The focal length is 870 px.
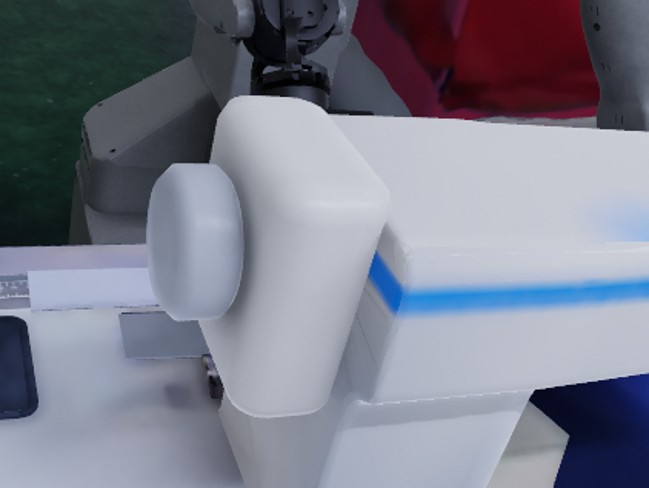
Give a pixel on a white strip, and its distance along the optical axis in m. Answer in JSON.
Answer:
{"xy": [97, 285], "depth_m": 0.639}

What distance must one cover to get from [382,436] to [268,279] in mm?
108

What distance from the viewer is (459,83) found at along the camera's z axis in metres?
2.224

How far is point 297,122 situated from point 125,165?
1.145 meters

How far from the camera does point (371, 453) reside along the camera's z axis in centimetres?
42.3

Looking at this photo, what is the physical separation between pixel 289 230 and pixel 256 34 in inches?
14.10

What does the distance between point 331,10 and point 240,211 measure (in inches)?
13.06

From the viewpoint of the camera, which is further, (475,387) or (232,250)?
(475,387)

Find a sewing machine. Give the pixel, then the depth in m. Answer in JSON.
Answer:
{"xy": [609, 264], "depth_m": 0.389}

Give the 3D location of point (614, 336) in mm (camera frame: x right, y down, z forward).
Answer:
(132, 42, 413)

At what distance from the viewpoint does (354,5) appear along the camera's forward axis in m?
1.275

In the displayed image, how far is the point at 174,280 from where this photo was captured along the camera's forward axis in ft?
1.219

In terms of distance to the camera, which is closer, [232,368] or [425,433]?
[232,368]

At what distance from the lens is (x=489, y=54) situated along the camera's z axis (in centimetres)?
220.7

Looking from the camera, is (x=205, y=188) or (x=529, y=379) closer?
(x=205, y=188)

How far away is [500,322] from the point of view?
0.378m

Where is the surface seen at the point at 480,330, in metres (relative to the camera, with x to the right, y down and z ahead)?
(0.065, 0.036, 0.375)

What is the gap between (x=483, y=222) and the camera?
37.7cm

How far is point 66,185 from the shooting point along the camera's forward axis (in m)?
2.058
